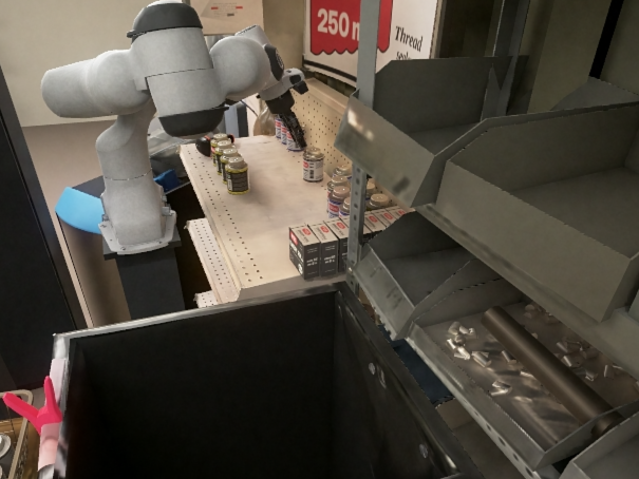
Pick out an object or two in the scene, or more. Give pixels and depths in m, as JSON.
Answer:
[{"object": "can", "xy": [314, 156], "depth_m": 1.396}, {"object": "wire basket", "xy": [18, 453], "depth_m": 0.915}, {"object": "emery roll box", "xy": [305, 240], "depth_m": 0.982}, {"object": "grey metal bin", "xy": [405, 127], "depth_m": 0.884}]

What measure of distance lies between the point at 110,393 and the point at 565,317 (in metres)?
0.79

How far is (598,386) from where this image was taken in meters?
0.67

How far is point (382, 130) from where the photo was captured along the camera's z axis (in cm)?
70.1

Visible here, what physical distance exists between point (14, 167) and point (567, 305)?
1.82 meters

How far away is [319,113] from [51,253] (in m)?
1.24

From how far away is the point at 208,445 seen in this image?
3.419ft

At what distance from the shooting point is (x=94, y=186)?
7.312 feet

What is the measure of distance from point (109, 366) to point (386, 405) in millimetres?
500

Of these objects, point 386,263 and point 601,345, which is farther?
point 386,263

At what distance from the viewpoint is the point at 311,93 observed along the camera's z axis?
154.7cm

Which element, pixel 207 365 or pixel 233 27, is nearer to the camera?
pixel 207 365

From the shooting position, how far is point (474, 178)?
0.56 m

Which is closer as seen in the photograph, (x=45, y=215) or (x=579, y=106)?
(x=579, y=106)

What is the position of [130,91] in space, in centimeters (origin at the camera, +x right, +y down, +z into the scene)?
(-31.3, -24.6, 78.1)

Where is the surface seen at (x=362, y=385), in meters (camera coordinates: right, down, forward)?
(0.082, 0.275, 0.880)

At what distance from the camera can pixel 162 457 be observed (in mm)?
1013

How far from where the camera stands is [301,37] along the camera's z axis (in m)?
1.74
